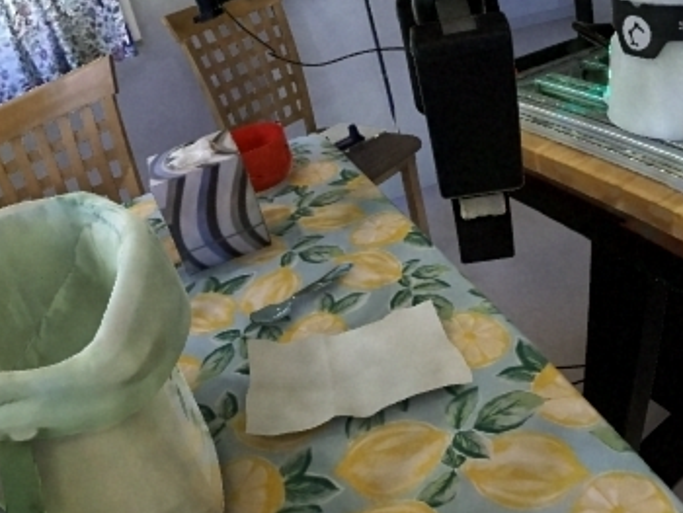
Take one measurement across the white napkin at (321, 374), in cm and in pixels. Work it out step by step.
True span ≈ 18.7 cm
Edge pixels: (247, 391), (454, 346)
Span in the image = sqrt((454 - 247)^2 + (391 - 346)^2) = 212 px
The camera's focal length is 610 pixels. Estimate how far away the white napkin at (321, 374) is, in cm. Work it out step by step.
Depth = focal length * true span / span in the image = 610 * 18.7 / 212 = 53.8 cm
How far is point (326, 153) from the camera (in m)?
0.969
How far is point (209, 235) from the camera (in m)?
0.727
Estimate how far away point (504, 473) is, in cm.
42.2
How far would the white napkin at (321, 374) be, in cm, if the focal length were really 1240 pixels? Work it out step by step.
Depth = focal length * true span / span in the image = 1240 * 18.7 / 212 = 109.4 cm
